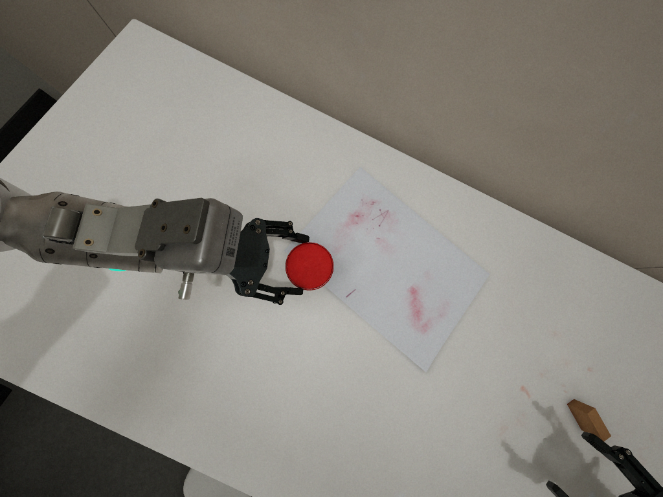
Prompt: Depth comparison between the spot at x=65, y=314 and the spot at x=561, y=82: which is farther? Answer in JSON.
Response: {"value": "spot at x=65, y=314"}

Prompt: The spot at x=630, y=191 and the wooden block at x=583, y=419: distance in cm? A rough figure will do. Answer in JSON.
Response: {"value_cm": 35}

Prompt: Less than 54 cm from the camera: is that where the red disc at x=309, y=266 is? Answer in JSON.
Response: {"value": true}

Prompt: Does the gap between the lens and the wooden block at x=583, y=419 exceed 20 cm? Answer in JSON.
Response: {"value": true}

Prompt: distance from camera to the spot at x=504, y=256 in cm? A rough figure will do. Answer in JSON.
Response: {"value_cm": 41}

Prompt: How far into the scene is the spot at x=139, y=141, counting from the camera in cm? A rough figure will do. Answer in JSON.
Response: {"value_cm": 39}

